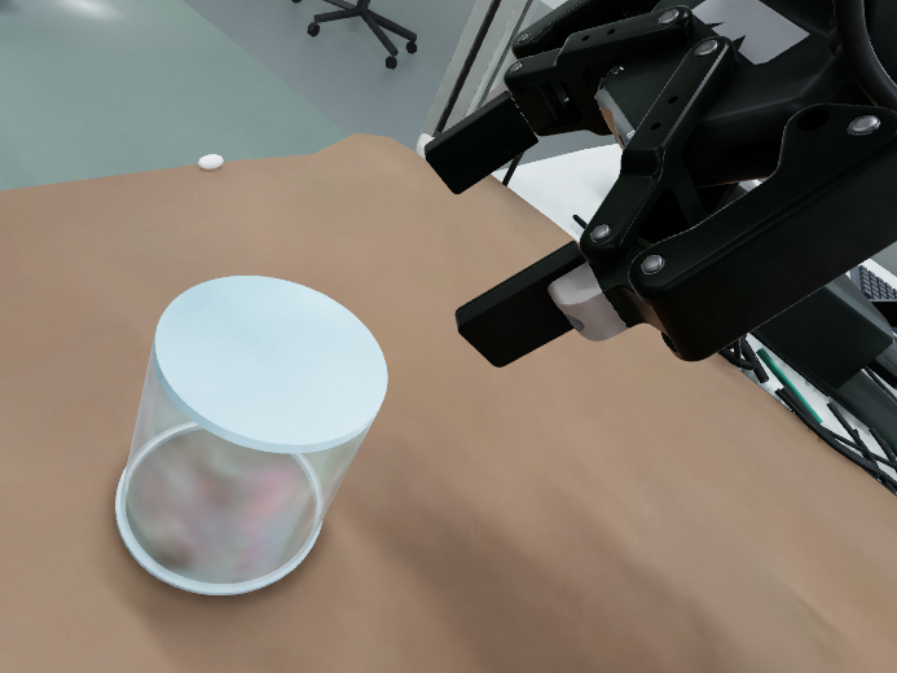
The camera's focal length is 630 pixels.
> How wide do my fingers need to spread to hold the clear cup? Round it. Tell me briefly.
Around 3 inches across.
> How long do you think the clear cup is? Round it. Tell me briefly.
Best guess, 5 inches.
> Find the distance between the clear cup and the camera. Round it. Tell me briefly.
Around 8 inches.
